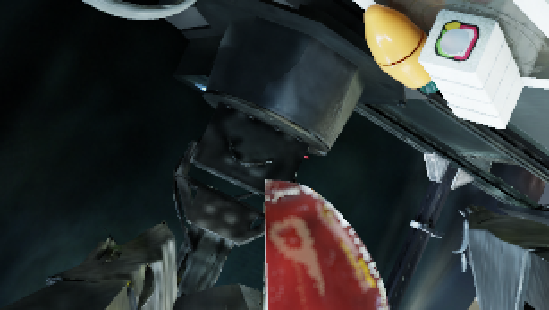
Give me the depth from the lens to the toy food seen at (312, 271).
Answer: 13.7 cm.
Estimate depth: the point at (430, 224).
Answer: Roughly 94.0 cm.
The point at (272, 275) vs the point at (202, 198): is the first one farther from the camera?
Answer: No.
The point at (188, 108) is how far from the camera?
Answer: 84.9 cm or so.
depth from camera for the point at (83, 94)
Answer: Roughly 76.4 cm from the viewpoint.
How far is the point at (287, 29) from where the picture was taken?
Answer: That's 63.2 cm.
